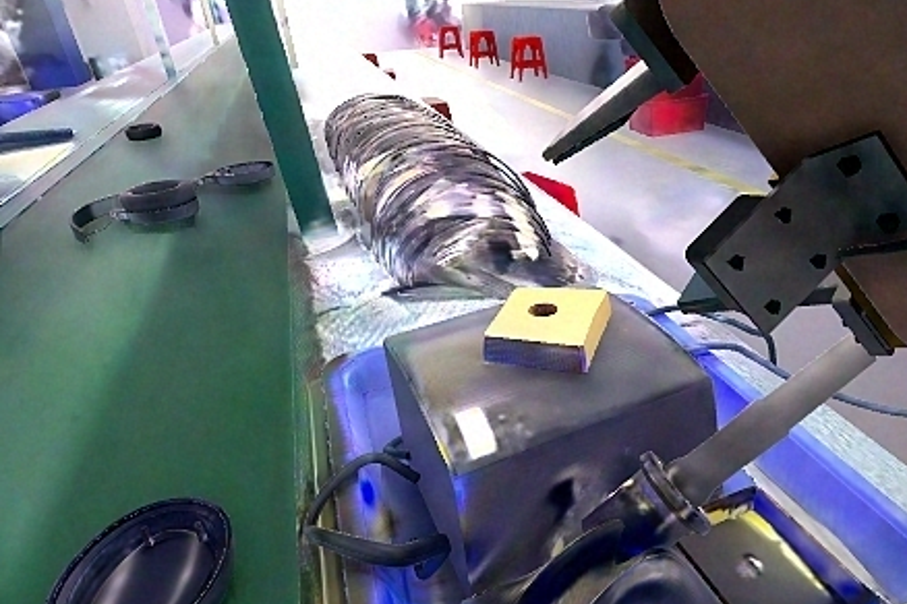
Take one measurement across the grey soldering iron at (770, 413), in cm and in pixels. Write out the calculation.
Actual size: about 2.0 cm
Edges: (758, 399), (788, 436)
Apparent size = sqrt((788 - 758)^2 + (436 - 399)^2) = 48 px
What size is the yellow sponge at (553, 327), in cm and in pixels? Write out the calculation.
Actual size: about 6.1 cm
Edges: (493, 321), (602, 333)
Apparent size = sqrt((602 - 493)^2 + (333 - 321)^2) = 110 px
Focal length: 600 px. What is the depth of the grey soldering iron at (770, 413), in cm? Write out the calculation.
Depth = focal length * actual size / apparent size = 600 * 2.0 / 48 = 25.0 cm
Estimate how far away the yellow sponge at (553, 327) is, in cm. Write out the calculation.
Depth = focal length * actual size / apparent size = 600 * 6.1 / 110 = 33.3 cm
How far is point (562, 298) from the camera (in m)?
0.351
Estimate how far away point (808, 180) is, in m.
0.146
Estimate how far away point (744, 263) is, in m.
0.147
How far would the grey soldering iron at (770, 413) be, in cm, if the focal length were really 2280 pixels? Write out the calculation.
Depth = focal length * actual size / apparent size = 2280 * 2.0 / 48 = 95.0 cm
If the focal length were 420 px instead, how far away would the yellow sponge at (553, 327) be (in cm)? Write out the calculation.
Depth = focal length * actual size / apparent size = 420 * 6.1 / 110 = 23.3 cm
